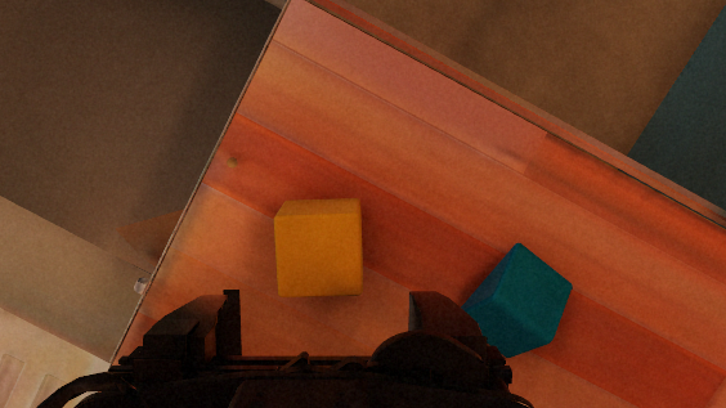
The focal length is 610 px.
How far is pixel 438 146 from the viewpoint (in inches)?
9.09

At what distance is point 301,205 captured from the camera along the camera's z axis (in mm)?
223

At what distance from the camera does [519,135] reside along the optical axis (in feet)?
0.755

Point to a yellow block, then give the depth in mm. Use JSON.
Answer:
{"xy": [325, 265], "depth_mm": 209}

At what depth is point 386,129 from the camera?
23.0 centimetres

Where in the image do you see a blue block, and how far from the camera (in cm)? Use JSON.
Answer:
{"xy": [502, 305], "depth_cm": 22.4}

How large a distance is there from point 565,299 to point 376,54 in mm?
118

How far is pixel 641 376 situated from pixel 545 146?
10.4 cm

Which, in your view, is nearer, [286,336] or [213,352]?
[213,352]

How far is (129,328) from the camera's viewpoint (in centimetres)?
24.6

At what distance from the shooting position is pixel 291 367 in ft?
0.445

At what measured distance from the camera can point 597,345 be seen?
0.809 feet

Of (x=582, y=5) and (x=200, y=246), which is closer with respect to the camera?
(x=200, y=246)

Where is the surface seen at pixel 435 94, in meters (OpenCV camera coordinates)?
(0.027, -0.041, 0.227)

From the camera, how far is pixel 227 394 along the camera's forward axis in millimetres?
132

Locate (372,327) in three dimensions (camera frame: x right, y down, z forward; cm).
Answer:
(0.4, 5.0, 24.5)

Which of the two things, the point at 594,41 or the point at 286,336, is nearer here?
the point at 286,336

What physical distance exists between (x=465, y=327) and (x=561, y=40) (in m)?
0.670

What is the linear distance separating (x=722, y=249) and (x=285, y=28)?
0.189 m
